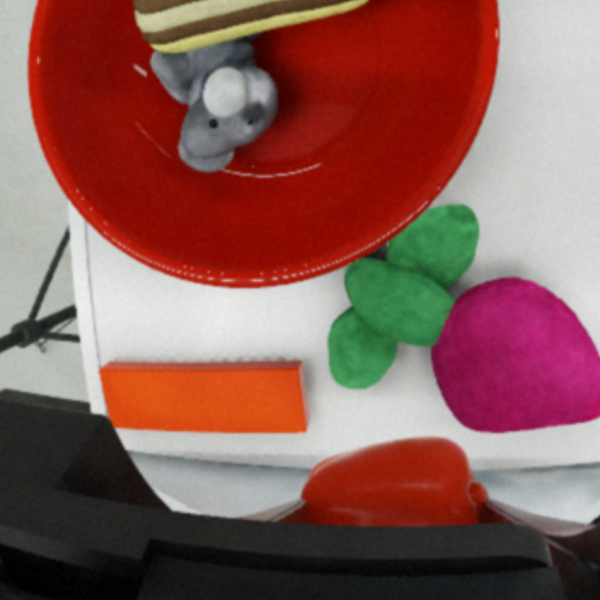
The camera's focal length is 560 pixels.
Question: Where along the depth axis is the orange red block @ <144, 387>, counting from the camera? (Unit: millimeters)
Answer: It's 238 mm away.

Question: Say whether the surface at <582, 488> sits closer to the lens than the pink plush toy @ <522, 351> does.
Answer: no

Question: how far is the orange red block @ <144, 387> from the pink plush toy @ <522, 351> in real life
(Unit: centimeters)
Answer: It's about 15.5 cm.

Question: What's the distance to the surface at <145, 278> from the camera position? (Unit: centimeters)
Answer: About 23.7 cm.

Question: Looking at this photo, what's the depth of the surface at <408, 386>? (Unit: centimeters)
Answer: It's roughly 22.9 cm from the lens.

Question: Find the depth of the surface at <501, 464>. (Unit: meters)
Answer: Looks like 0.231 m.

